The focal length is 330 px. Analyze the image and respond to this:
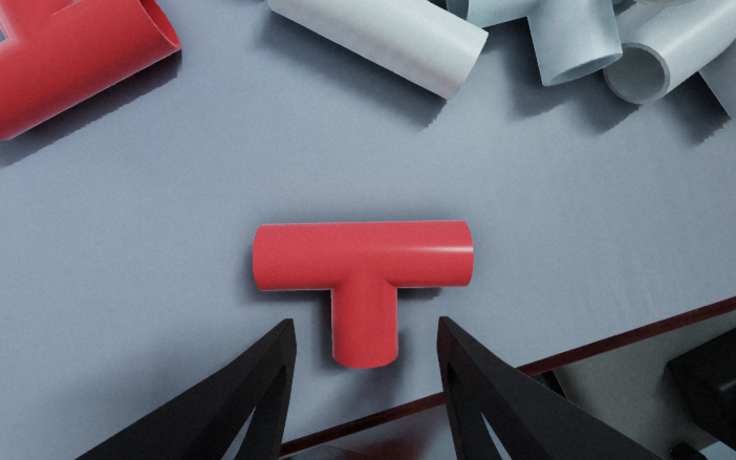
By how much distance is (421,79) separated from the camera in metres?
0.114

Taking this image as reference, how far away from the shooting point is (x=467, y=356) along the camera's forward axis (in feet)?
0.272

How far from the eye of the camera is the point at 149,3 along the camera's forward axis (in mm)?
119

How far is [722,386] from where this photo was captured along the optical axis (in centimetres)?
49.5

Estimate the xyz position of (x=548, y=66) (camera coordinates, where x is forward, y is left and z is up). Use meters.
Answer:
(0.115, -0.063, 0.057)

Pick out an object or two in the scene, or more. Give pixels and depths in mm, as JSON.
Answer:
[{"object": "red tee fitting", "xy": [361, 291], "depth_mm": 109}]

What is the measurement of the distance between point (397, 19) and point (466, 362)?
0.336ft

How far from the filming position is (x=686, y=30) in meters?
0.105

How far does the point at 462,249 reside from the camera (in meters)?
0.109

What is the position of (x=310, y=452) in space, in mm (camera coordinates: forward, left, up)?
(771, 130, -509)

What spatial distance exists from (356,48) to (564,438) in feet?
0.390

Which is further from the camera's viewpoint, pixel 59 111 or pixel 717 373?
pixel 717 373

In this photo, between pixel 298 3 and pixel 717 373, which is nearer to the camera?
pixel 298 3

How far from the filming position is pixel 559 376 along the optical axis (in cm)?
61.3

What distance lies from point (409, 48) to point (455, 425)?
0.115 metres

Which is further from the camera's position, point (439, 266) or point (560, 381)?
point (560, 381)

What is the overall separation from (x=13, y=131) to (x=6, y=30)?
33mm

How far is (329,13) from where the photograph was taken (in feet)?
0.350
